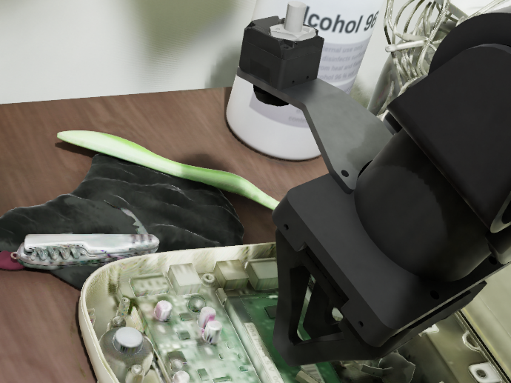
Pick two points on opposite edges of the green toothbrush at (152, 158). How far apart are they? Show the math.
Actual size: about 12.4 cm
Edge pixels: (68, 131), (273, 198)
Size in the image = sqrt((273 - 68)^2 + (198 - 131)^2) = 216 px
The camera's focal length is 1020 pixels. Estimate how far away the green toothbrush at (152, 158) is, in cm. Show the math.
Distance from the camera = focal length * actual size / size in the image = 1020 * 12.4 / 216 = 58.6 cm
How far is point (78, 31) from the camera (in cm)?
72.7
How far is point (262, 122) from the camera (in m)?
0.629
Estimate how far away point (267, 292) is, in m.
0.529
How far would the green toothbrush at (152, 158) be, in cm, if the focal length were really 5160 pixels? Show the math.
Distance from the camera = focal length * actual size / size in the image = 5160 * 12.4 / 216 = 296.2 cm
